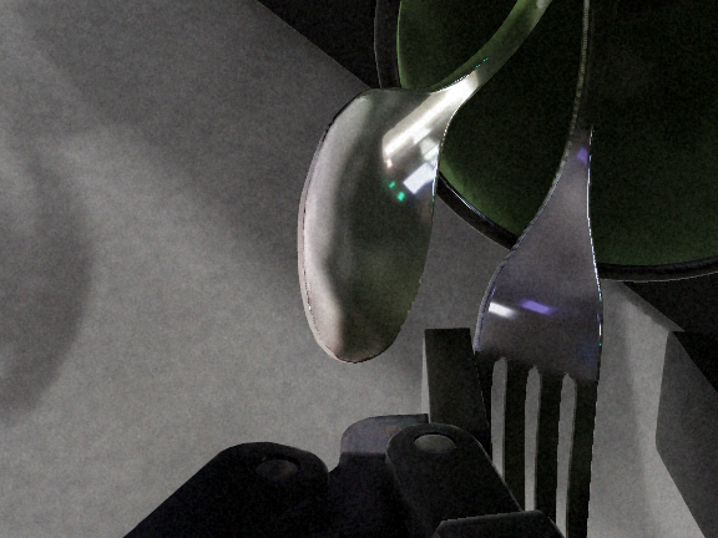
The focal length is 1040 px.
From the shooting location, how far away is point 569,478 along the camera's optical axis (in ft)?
0.55

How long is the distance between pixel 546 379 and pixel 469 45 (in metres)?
0.10

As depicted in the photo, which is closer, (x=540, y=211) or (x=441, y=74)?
(x=540, y=211)

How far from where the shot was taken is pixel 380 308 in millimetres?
163

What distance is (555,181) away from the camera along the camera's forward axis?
0.19 m

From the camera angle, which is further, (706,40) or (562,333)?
(706,40)

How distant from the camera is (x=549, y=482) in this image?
0.17 metres

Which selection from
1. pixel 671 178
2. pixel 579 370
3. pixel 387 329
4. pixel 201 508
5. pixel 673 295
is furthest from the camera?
pixel 673 295

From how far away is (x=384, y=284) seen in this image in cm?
16.7

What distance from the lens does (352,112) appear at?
6.36 inches

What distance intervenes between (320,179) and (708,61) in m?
0.13

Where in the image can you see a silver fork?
[550, 319]

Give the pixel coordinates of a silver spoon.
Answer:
[385,226]

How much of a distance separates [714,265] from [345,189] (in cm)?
6.9

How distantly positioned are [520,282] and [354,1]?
129mm

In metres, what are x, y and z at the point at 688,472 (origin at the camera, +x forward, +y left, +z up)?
(0.154, -0.049, -0.030)

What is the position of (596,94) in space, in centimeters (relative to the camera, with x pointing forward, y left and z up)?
(19.1, -4.4, 3.2)

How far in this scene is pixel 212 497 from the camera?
0.364 feet

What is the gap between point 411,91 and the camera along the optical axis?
0.17m
